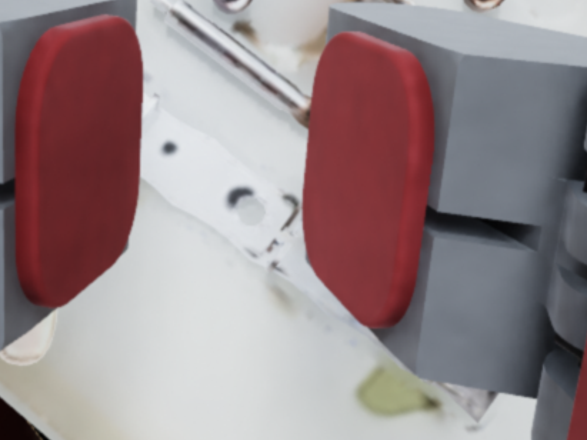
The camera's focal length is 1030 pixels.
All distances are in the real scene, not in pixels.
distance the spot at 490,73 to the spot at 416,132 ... 0.009 m
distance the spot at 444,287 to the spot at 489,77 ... 0.022 m
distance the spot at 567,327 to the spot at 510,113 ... 0.021 m
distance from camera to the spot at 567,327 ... 0.095 m
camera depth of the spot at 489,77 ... 0.100 m
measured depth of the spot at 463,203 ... 0.104 m
